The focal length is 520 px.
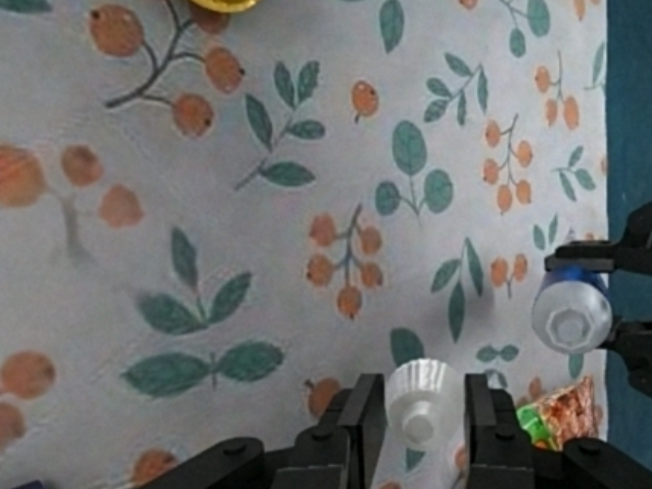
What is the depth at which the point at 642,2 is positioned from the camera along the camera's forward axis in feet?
1.701

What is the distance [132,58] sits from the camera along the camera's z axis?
0.271 meters

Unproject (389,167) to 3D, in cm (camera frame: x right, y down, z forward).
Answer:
(4.8, -4.9, 34.8)

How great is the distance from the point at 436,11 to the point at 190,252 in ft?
0.761

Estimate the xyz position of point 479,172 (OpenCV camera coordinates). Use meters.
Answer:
(0.124, -0.055, 0.391)

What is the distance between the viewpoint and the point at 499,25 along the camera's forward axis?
1.304 ft

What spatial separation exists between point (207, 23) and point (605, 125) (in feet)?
1.292

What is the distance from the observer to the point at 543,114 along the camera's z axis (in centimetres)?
43.1

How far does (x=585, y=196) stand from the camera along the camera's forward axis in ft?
1.550

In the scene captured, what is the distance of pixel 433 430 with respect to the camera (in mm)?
139

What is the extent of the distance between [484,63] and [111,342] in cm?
30.8

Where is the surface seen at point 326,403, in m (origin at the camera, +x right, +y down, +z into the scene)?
(0.005, 0.100, 0.323)

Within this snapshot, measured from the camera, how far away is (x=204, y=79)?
0.285 m

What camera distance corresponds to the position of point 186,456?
0.928 ft

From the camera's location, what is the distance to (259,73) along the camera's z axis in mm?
301

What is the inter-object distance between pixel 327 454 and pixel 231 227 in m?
0.195
